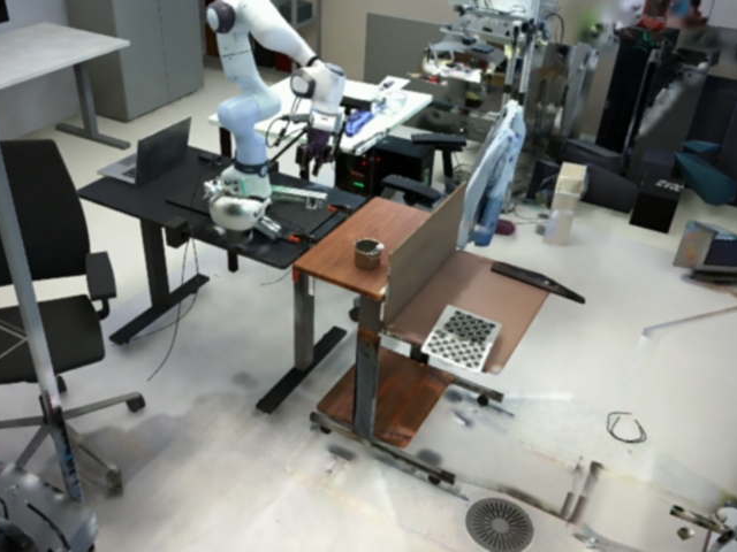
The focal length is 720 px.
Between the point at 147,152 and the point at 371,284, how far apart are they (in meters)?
1.129

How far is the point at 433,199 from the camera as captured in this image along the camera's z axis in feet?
9.722

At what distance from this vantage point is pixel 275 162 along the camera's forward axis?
3.056 metres

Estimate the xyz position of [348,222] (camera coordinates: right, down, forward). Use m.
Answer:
(-0.075, -0.200, 2.688)

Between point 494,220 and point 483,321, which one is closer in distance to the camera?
point 483,321

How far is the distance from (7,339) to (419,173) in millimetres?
2358

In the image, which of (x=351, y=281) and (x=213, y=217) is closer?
(x=351, y=281)

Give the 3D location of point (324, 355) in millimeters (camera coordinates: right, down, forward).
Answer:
(-195, 351, 3160)

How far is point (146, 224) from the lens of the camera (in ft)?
10.167

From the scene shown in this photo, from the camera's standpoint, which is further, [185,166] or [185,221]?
[185,166]

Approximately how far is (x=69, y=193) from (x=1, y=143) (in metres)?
0.266

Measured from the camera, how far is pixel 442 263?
271.7cm

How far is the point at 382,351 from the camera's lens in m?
3.155

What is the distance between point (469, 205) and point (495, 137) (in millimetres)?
299

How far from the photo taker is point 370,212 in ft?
9.066

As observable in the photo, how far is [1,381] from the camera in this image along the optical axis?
2.280 metres

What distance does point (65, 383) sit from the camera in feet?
9.654
